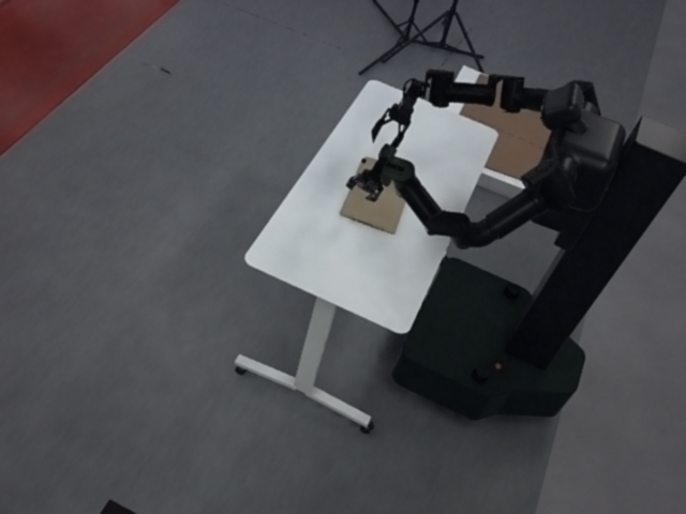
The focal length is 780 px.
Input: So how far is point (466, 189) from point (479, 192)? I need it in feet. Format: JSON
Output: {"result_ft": 4.0}
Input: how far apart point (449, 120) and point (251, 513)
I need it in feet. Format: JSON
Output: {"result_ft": 5.8}
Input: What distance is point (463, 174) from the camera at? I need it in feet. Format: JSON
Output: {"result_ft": 10.0}
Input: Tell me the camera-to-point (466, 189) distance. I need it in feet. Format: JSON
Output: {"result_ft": 9.8}
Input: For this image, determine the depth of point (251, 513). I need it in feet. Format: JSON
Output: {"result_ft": 9.3}
